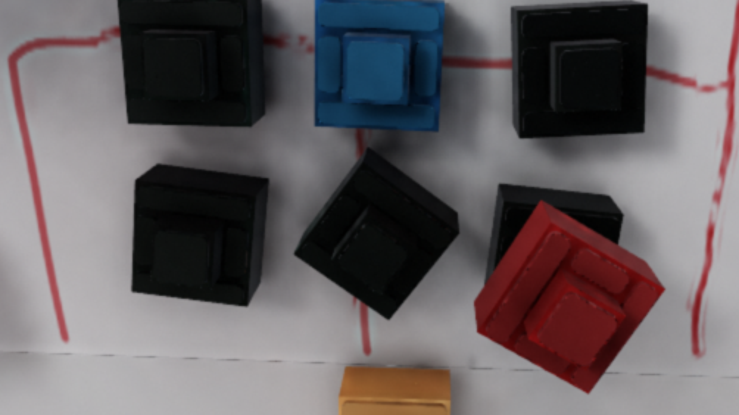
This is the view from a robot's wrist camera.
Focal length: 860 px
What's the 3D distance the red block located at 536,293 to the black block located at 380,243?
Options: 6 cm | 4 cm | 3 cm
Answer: 4 cm
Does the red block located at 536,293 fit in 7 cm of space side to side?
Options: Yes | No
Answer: Yes
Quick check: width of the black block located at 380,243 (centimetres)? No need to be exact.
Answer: 3 cm
